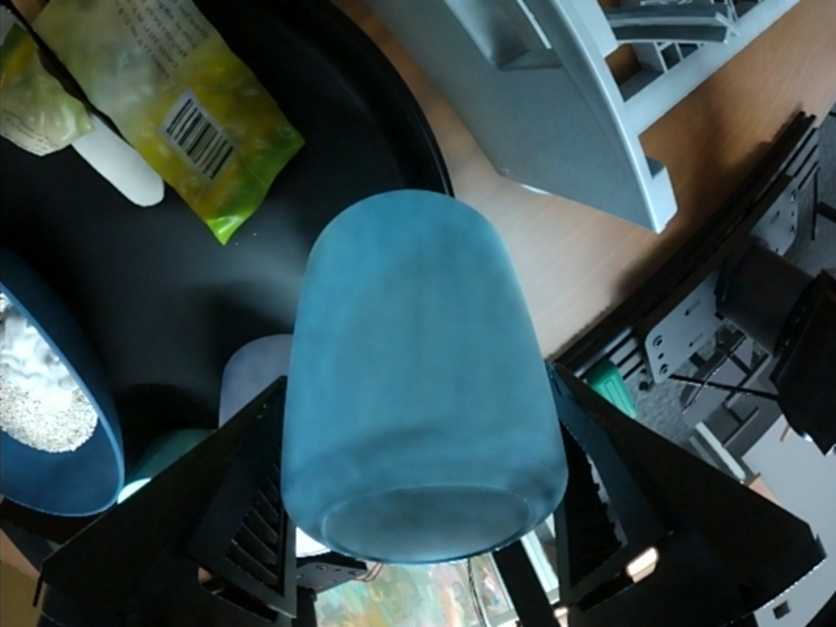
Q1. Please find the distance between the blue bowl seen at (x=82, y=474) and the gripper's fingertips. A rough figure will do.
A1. 10 inches

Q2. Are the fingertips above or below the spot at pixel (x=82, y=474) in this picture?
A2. above

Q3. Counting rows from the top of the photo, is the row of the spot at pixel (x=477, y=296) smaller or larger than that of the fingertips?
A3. smaller

